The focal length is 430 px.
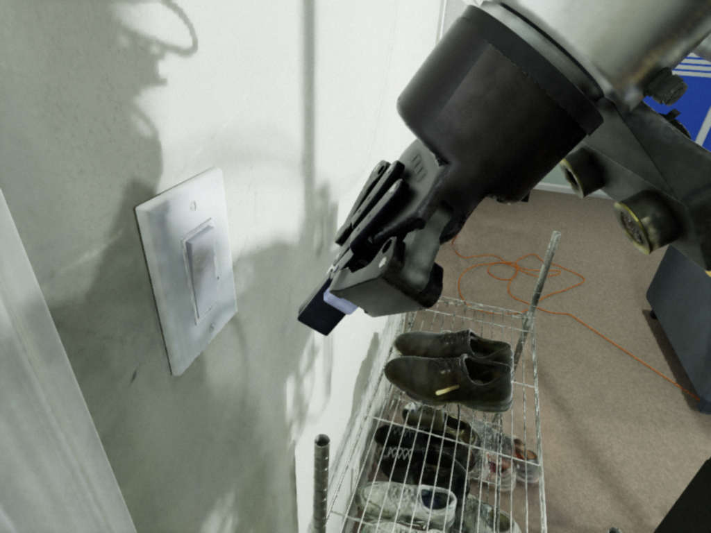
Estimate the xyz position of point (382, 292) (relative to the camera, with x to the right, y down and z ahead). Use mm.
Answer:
(11, 11, 180)

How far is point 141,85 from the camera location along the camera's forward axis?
0.725ft

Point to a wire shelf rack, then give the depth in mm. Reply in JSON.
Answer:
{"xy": [321, 456], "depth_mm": 598}

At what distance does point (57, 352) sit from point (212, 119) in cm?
17.2

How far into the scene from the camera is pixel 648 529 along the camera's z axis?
1.398 metres

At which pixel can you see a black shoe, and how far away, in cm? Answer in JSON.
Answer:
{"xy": [454, 388], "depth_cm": 103.7}

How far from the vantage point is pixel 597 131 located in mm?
204

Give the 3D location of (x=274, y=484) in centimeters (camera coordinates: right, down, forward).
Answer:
(-10.5, 28.2, 55.5)

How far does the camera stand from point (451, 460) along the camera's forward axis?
1295 millimetres

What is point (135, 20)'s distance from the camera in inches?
8.27

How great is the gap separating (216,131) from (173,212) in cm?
7.4

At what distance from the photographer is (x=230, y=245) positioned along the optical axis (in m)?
0.324

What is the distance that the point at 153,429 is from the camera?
28.4 centimetres

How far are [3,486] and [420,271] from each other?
19.6 cm

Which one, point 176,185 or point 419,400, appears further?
point 419,400

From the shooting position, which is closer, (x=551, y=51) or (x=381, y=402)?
(x=551, y=51)

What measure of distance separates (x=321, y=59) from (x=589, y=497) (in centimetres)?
167.9

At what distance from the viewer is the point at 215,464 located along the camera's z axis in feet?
1.251

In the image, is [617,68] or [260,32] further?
[260,32]

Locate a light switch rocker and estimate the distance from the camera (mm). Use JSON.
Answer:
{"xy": [200, 274], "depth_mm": 288}
